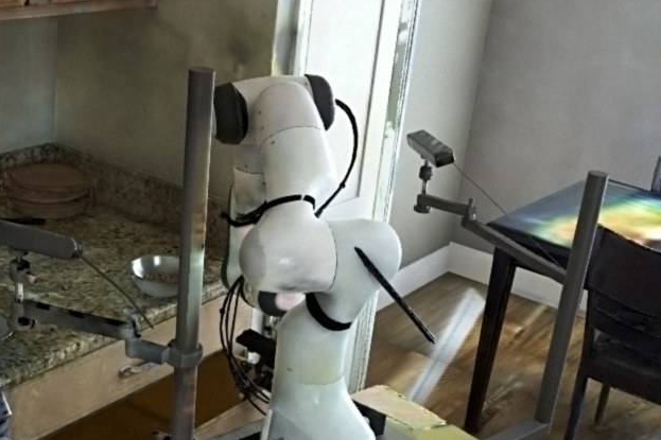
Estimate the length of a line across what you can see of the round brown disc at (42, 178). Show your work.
Actual size ≈ 18.5 cm
Edge pixels: (7, 178), (93, 178)
Size in the image = 93 − 7 = 86 px
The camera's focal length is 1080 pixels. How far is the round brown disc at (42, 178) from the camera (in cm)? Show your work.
Depth = focal length × actual size / size in the image = 1080 × 18.5 / 86 = 232.3 cm
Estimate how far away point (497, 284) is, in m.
3.364
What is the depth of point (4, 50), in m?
2.398
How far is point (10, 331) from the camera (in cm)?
180.0
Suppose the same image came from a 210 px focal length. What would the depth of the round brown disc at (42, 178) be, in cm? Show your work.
Depth = focal length × actual size / size in the image = 210 × 18.5 / 86 = 45.2 cm
